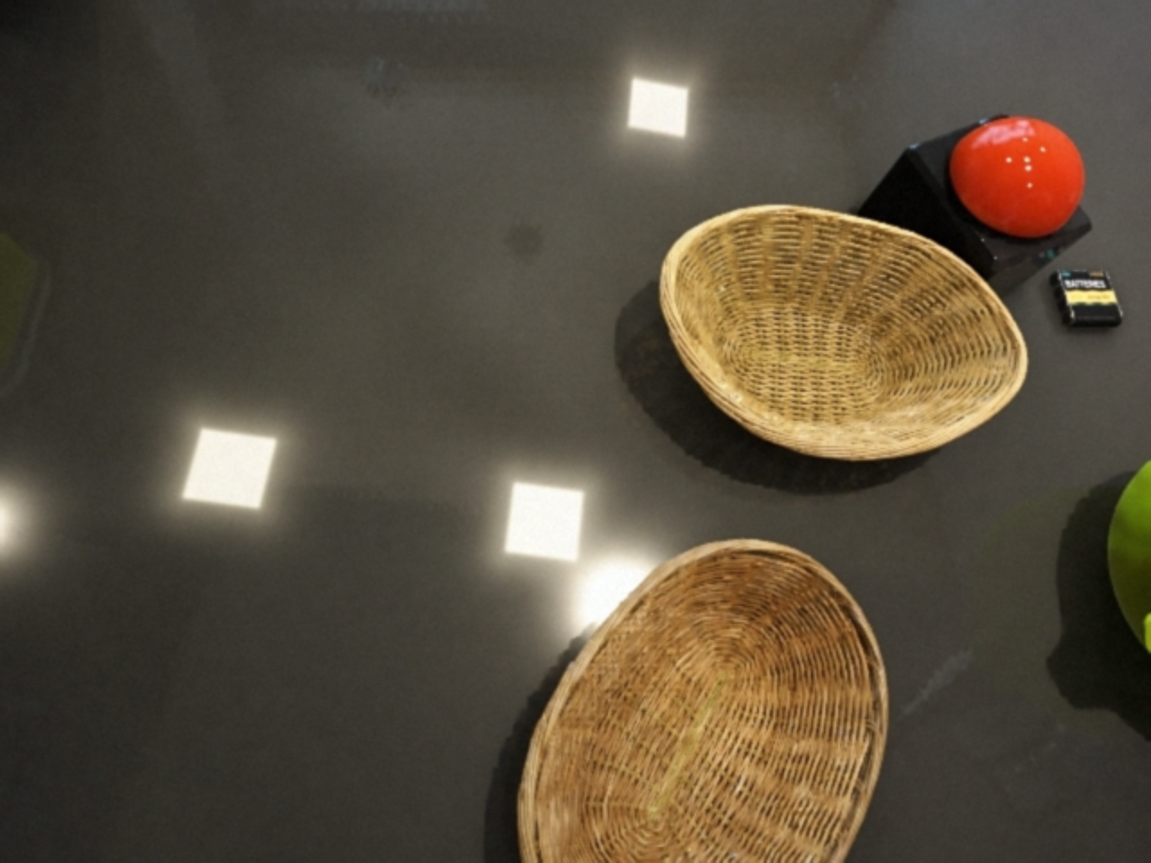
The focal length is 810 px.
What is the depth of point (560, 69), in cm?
61.9
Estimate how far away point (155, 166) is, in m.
0.535
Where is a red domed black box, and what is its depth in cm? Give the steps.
Position in the image: (997, 200)
Edges: (911, 146), (1078, 240)
Apparent size = √((1078 − 911)² + (240 − 146)²) = 192 px
Real size ≈ 12.8 cm
Depth = focal length × real size ÷ apparent size = 810 × 12.8 ÷ 192 = 54.0 cm
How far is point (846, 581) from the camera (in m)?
0.506
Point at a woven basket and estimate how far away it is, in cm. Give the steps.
Position in the image: (574, 723)
Edges: (548, 701), (887, 701)
Apparent size = 887 − 548 = 339 px
Real size ≈ 18.0 cm
Depth = focal length × real size ÷ apparent size = 810 × 18.0 ÷ 339 = 43.0 cm
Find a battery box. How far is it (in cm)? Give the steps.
Position in the image: (1088, 308)
Edges: (1056, 299), (1114, 299)
Apparent size = 1114 − 1056 = 58 px
Real size ≈ 4.4 cm
Depth = focal length × real size ÷ apparent size = 810 × 4.4 ÷ 58 = 61.4 cm
